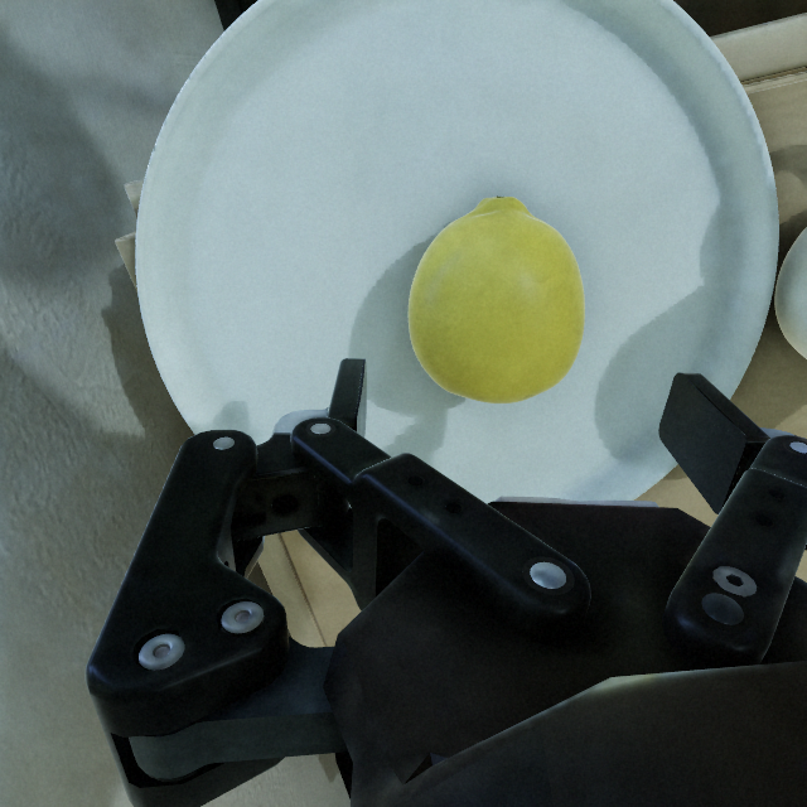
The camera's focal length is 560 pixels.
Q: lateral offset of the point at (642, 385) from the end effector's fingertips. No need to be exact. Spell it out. eight centimetres right
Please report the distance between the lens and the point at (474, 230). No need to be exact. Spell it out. twenty centimetres
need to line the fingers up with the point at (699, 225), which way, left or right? right
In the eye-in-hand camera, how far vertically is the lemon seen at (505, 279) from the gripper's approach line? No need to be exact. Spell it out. two centimetres up
